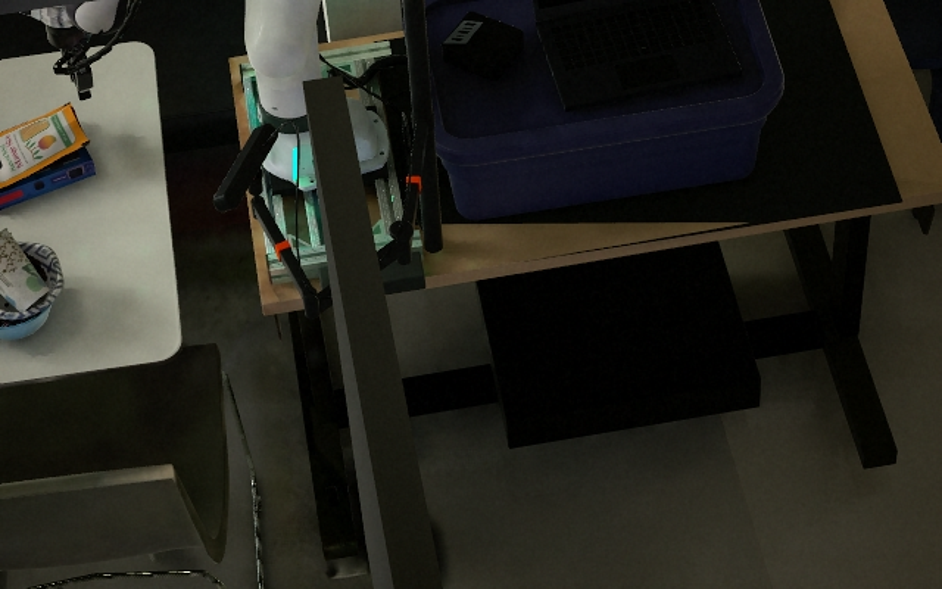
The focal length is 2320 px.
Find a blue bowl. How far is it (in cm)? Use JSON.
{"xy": [21, 333], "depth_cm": 382.5}
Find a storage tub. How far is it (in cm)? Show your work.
Location: (545, 180)
Opposite edges: (451, 187), (757, 145)
Apparent size = √((757 - 451)² + (187 - 145)²) = 309 px
True size ≈ 52.5 cm
Depth = focal length · true size / apparent size = 2320 · 52.5 / 309 = 394.2 cm
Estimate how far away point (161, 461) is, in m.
4.061
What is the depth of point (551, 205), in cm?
398.1
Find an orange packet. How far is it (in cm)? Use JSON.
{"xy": [27, 155], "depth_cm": 402.1}
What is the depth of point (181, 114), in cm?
453.3
